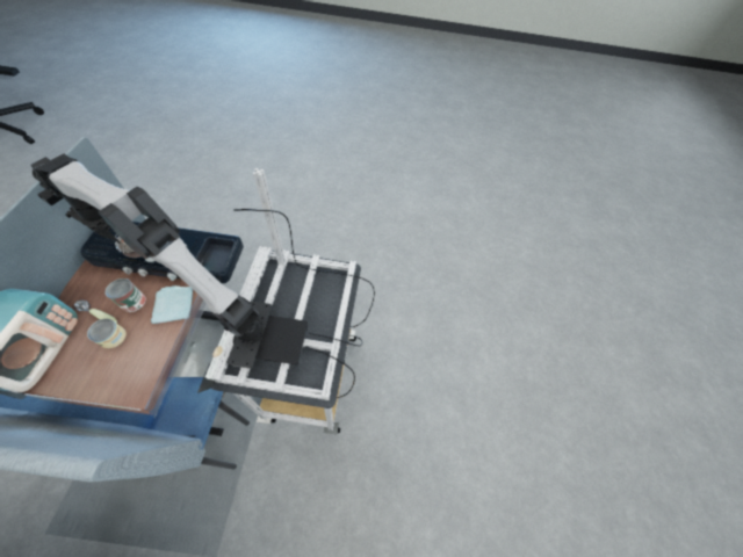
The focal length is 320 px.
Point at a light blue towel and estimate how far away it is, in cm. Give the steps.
Pixel: (170, 308)
Opposite edges: (154, 304), (191, 304)
Size in pixels = 191 − 154 = 37 px
True size ≈ 10.7 cm
Distance = focal length × true size / size in pixels = 320 × 10.7 / 37 = 92.5 cm
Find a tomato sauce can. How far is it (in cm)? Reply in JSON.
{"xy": [124, 293], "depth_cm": 91.6}
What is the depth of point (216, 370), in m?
0.892
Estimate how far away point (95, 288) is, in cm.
99.9
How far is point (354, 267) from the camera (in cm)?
111.4
